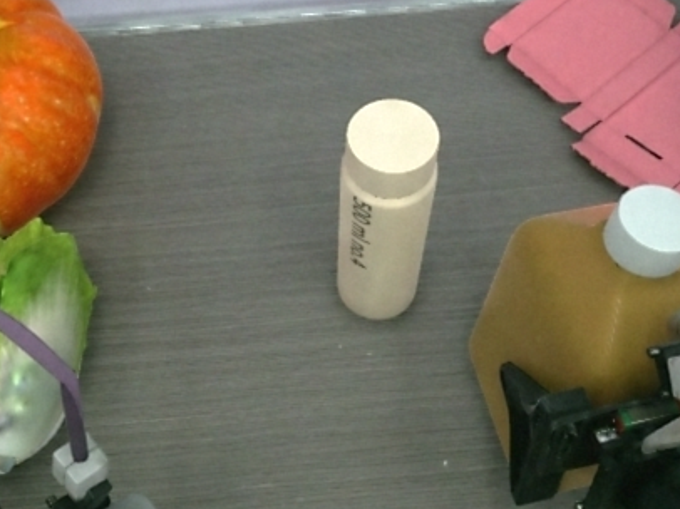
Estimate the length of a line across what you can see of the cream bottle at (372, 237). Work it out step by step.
Real size ≈ 5.7 cm
Endpoints: (338, 235), (425, 241)
Apparent size = √((425 - 338)² + (241 - 235)²) = 87 px
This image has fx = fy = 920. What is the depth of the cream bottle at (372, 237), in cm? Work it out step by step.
Depth = focal length · real size / apparent size = 920 · 5.7 / 87 = 60.3 cm
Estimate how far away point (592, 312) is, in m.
0.446
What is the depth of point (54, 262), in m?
0.631
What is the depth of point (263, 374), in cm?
67.0
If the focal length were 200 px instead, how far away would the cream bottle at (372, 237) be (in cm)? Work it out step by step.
Depth = focal length · real size / apparent size = 200 · 5.7 / 87 = 13.1 cm
